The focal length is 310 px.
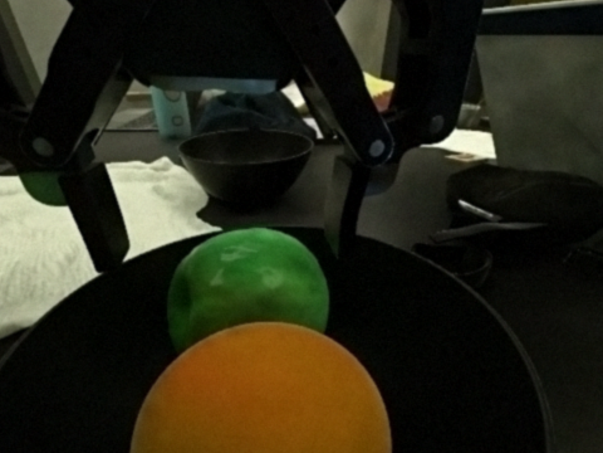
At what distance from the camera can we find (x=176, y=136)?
0.70 metres

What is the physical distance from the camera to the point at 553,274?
0.28 m

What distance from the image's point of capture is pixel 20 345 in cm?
9.7

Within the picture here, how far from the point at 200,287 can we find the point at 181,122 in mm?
667

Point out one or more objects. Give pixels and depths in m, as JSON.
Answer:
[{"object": "black pouch", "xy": [550, 200], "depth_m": 0.309}, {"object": "orange ball", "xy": [235, 424], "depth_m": 0.058}, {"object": "black bowl", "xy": [222, 174], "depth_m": 0.347}]

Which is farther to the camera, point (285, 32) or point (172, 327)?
point (172, 327)

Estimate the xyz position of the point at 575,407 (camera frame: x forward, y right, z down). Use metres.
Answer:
(0.168, 0.154, 0.104)

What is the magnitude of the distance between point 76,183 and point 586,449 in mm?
253

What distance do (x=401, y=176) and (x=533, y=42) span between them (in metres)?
0.20

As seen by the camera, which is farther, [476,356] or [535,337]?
[535,337]

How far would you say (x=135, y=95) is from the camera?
48.76 inches

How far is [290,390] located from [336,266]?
116 millimetres

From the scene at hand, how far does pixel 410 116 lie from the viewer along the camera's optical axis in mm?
111

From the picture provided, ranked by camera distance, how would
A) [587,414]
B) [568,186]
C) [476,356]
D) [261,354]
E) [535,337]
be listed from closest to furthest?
[261,354]
[476,356]
[587,414]
[535,337]
[568,186]

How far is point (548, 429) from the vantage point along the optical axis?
70 mm

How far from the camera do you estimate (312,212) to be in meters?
0.39

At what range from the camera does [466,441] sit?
0.09 meters

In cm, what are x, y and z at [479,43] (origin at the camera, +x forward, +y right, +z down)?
(44.7, 21.9, -21.9)
